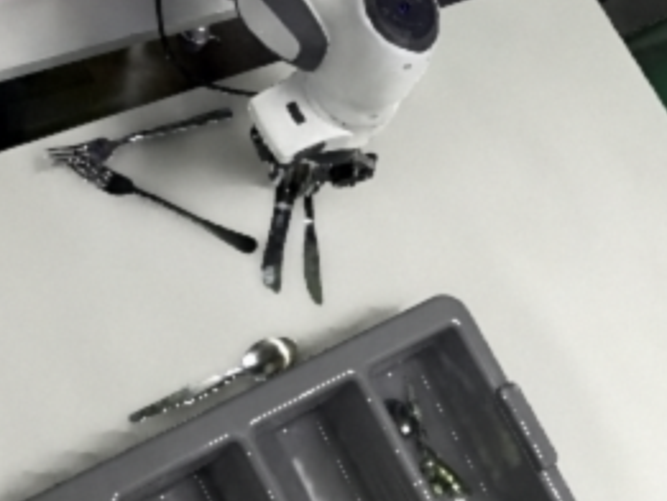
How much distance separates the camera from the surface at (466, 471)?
Approx. 40.1 inches

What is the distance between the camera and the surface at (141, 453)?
Approx. 33.5 inches

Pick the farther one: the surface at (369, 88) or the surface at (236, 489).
The surface at (236, 489)

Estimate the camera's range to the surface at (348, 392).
Approx. 37.2 inches

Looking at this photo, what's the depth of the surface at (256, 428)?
Approx. 35.0 inches

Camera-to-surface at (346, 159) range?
Approx. 37.3 inches

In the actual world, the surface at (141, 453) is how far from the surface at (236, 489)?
Approx. 4.4 inches

